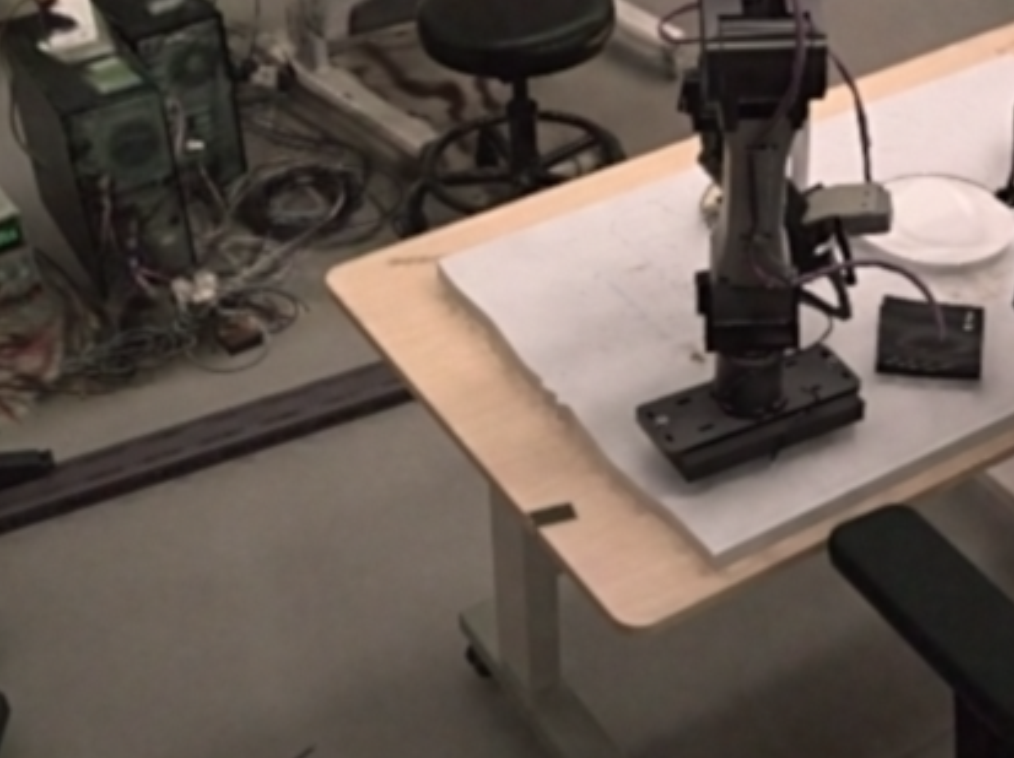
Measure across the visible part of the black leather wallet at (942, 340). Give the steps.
Physical size ≈ 10.0 cm
Endpoints: (876, 334), (984, 344)
Size in the image = √((984 − 876)² + (344 − 334)²) = 108 px
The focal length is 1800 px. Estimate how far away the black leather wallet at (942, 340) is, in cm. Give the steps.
Depth = focal length × physical size ÷ size in the image = 1800 × 10.0 ÷ 108 = 166.7 cm
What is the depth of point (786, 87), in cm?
134.5
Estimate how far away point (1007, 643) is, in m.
1.324
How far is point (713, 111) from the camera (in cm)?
160.4
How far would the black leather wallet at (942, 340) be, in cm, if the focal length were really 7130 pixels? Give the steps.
Depth = focal length × physical size ÷ size in the image = 7130 × 10.0 ÷ 108 = 660.2 cm
